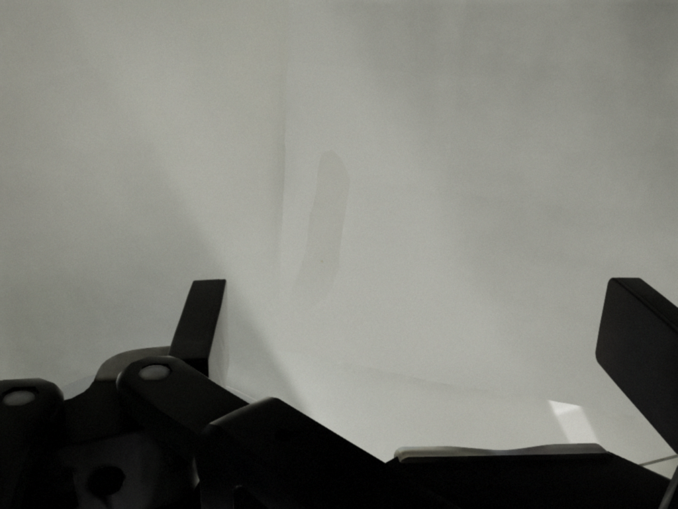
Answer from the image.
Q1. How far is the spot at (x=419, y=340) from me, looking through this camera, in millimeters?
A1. about 306 mm

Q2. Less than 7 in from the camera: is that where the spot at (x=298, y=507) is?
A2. yes

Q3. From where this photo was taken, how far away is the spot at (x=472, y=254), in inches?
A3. about 11.2 in

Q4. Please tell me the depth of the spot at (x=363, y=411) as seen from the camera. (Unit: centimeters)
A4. about 32.8 cm

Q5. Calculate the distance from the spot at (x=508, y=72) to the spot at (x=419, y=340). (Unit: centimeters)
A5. about 11.9 cm

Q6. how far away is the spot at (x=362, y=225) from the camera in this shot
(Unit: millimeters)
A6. about 295 mm

